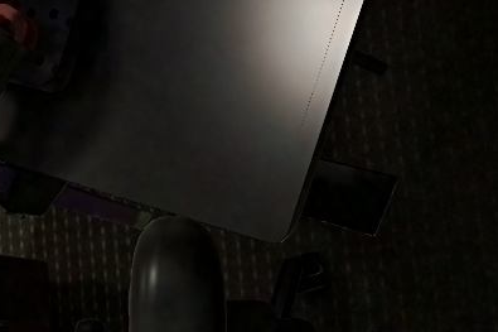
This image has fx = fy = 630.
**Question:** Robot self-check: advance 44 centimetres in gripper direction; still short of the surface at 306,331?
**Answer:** no

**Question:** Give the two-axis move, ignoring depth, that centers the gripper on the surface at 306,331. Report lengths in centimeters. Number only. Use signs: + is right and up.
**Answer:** +10.7, -23.7

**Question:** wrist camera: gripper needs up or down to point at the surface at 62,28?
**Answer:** up

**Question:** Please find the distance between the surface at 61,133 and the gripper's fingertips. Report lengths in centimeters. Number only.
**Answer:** 20.5

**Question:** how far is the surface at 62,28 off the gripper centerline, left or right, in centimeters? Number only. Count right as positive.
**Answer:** -6.6

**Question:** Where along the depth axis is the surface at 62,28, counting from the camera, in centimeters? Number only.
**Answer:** 33.0

